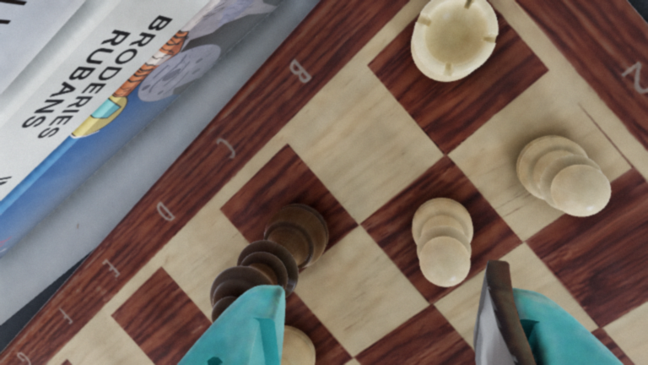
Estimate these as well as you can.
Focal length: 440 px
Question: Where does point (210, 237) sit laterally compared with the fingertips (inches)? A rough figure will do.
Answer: left: 2

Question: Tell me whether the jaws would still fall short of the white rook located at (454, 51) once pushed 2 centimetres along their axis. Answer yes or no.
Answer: yes

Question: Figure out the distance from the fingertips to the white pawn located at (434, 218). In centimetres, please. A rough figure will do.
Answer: 4

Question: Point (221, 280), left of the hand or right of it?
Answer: left

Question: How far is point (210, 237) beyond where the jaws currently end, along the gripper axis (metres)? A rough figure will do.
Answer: 0.05

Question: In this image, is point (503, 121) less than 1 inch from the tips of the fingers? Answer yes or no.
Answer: no

